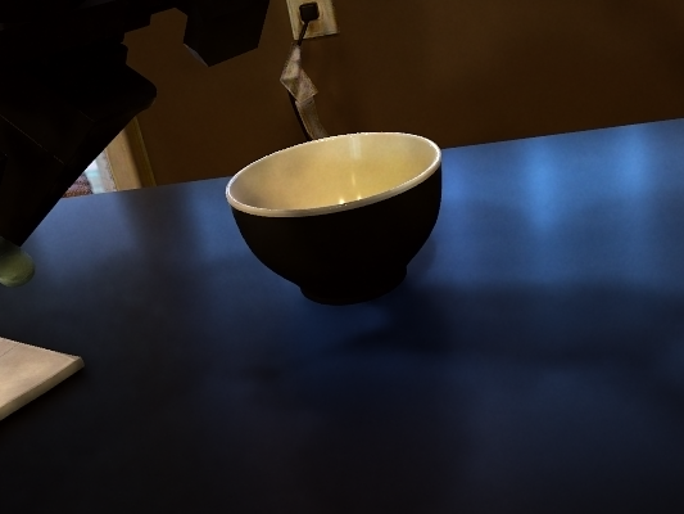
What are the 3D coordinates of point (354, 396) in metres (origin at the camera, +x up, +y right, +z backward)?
(-0.059, 0.005, -0.320)

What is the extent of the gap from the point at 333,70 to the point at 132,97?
3.231 ft

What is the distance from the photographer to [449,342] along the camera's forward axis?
0.344 metres

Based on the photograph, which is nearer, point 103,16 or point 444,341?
point 103,16

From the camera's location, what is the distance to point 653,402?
28.3 cm

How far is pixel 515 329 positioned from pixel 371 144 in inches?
5.78

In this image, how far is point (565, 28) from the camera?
1110 millimetres

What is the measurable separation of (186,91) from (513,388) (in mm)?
1027

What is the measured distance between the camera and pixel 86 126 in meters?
0.216

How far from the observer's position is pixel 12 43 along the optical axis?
6.87 inches

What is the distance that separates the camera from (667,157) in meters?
0.498

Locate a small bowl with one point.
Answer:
(365, 233)

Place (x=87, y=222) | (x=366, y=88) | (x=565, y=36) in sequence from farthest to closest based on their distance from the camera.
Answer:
(x=366, y=88)
(x=565, y=36)
(x=87, y=222)

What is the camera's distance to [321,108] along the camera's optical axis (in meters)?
1.211

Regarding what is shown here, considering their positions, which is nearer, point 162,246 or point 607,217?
point 607,217

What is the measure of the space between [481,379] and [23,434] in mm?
203

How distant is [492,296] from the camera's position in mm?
375

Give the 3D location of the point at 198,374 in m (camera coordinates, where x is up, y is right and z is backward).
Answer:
(-0.055, -0.068, -0.357)
